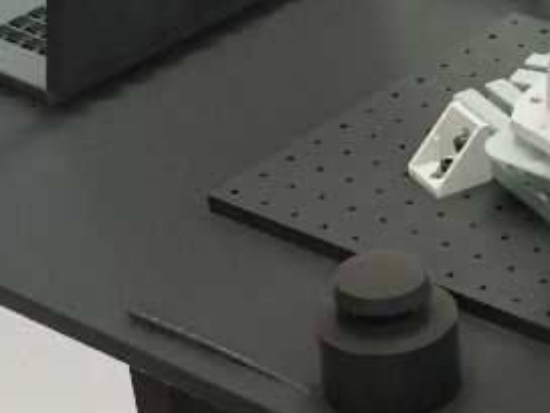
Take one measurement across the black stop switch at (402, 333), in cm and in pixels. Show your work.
True size ~ 7.8 cm
Edges: (317, 344), (458, 327)
Size in pixels = sqrt((458 - 317)**2 + (344 - 327)**2) = 142 px
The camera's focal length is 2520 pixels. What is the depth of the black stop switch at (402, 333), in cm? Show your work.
Depth = focal length * true size / size in pixels = 2520 * 7.8 / 142 = 138.4 cm
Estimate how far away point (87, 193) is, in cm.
161.3
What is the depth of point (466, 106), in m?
1.581
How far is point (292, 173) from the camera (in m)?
1.599
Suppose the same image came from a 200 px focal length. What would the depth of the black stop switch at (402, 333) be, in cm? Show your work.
Depth = focal length * true size / size in pixels = 200 * 7.8 / 142 = 11.0 cm
